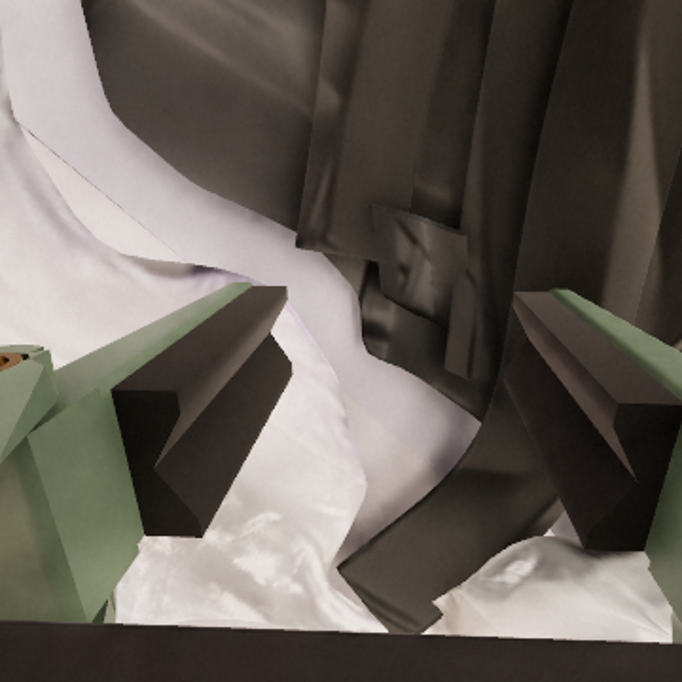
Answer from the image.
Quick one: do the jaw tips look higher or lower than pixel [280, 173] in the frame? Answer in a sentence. In the frame, the jaw tips appear lower than pixel [280, 173].
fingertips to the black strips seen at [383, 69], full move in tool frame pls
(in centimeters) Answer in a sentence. That's 0.5 cm to the left, 6.1 cm up and 4.6 cm forward.
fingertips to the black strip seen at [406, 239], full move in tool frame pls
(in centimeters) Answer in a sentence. That's 0.2 cm to the right, 1.4 cm up and 4.9 cm forward.
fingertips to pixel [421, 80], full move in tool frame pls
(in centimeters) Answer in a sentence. That's 0.6 cm to the right, 5.8 cm up and 4.6 cm forward.
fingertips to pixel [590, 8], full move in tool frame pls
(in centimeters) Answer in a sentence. That's 4.3 cm to the right, 6.9 cm up and 2.6 cm forward.
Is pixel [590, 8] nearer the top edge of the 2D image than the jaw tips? Yes.
